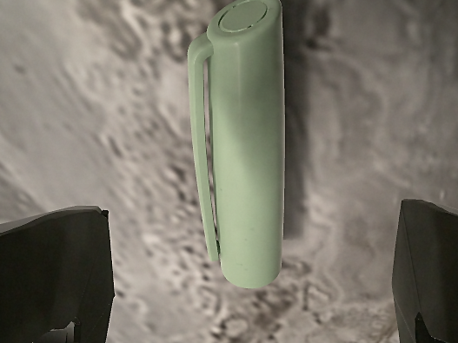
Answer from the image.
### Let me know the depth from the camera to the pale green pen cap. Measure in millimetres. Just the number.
99

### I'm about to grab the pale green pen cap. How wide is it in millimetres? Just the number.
16

